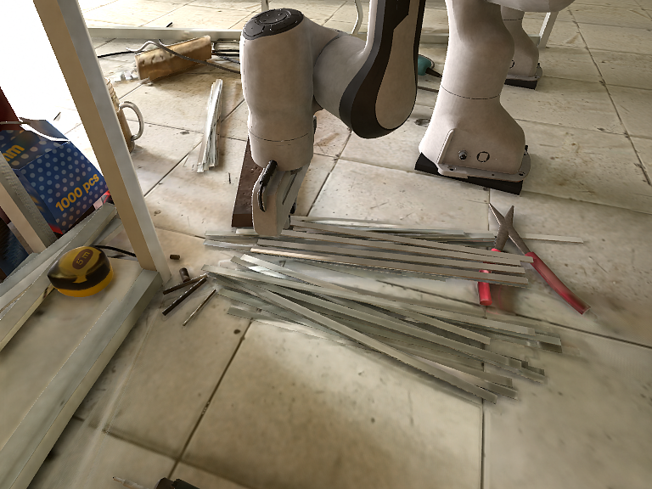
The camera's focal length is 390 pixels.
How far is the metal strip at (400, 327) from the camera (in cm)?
51.7
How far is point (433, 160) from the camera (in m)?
0.795
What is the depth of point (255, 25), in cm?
43.5
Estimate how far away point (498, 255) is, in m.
0.616
